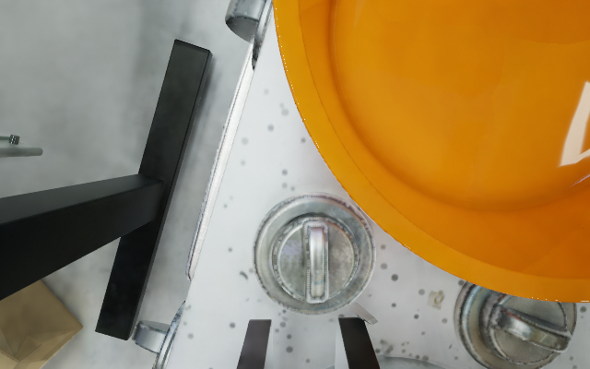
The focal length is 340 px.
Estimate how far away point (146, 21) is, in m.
0.68
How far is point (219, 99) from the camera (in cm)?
69.6
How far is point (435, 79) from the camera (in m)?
0.12
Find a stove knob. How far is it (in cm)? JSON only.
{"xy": [315, 243], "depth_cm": 12.8}
